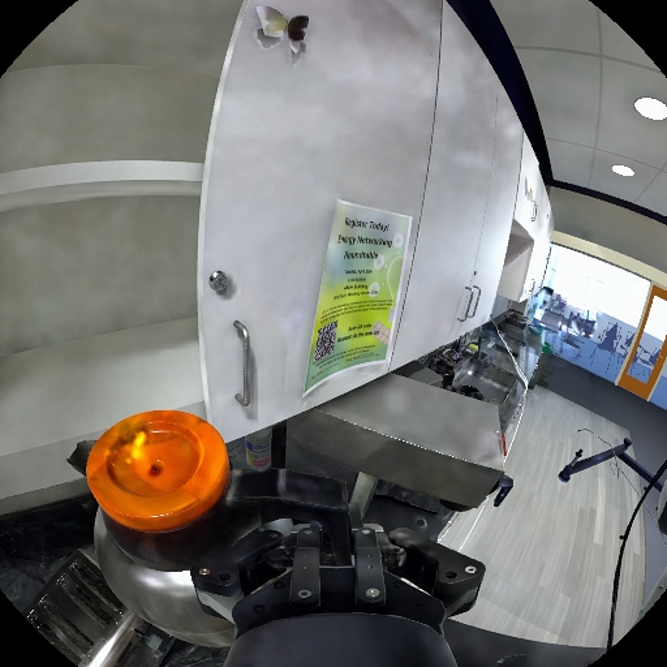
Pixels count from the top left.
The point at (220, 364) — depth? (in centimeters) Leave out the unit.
32.3
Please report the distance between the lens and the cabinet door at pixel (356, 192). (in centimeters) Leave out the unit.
37.1
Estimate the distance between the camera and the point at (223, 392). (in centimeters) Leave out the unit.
34.0
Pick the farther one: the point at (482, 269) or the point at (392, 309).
point at (482, 269)
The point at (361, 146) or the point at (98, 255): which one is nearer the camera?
point at (361, 146)
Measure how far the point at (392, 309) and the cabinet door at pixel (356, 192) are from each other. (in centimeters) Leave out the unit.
22.5
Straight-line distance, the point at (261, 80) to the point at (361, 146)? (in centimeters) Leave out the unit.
17.3
